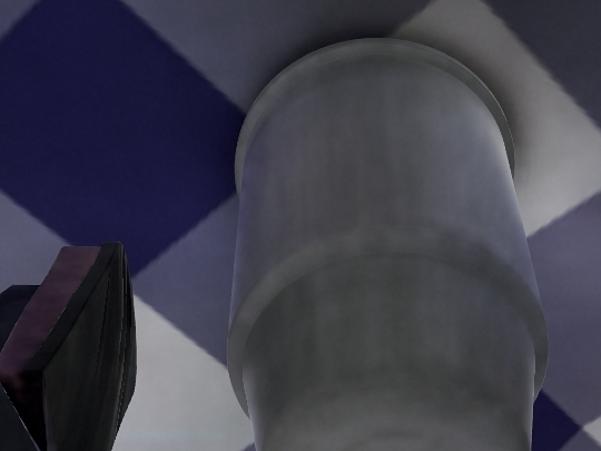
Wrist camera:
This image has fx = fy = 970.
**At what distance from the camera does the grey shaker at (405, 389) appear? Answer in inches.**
Maybe 3.7 in.

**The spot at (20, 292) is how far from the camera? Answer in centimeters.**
11.8 cm.

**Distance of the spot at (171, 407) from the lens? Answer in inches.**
About 7.5 in.

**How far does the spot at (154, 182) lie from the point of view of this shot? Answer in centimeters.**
16.4 cm or so.

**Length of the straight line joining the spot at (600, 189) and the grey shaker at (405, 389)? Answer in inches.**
About 3.2 in apart.

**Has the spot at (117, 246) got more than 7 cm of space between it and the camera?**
Yes

